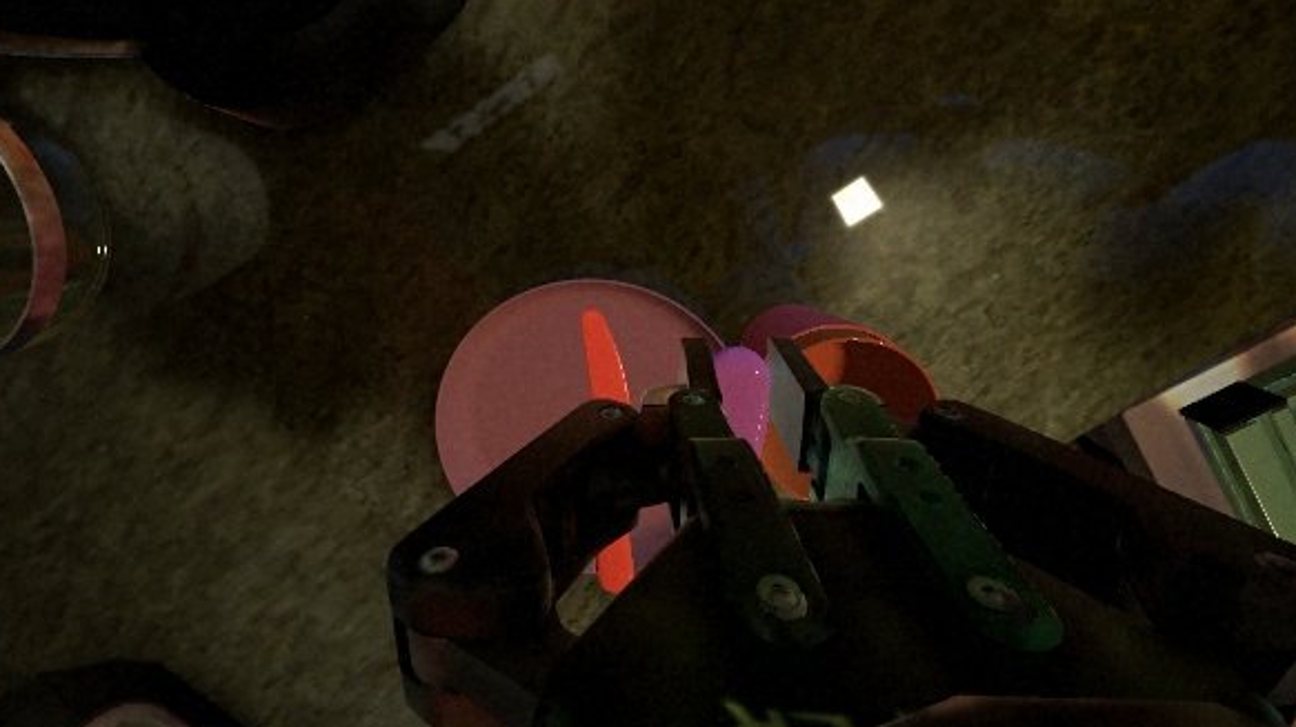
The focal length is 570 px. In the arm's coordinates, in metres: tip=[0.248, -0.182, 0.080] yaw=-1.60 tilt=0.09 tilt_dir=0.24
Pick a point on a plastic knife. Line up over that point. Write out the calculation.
Plastic knife: at (603, 381)
Spot straight below the gripper: (691, 272)
Error right in the image ≈ -0.050 m
Error up in the image ≈ -0.063 m
Image right, in the arm's axes = (cos(yaw), sin(yaw)) = (cos(-1.60), sin(-1.60)) = (-0.029, -1.000)
Image up, in the arm's axes = (-sin(yaw), cos(yaw)) = (1.000, -0.029)
Move = error right · image right + error up · image up = -0.050 · (-0.029, -1.000) + (-0.063) · (1.000, -0.029) = (-0.062, 0.052) m
New position = tip + move = (0.248, -0.182) + (-0.062, 0.052) = (0.186, -0.130) m
Length of the move = √((-0.062)² + 0.052²) = 0.081 m
Lined up before moving (within 0.02 m)? 0.081 ≥ 0.02, so no
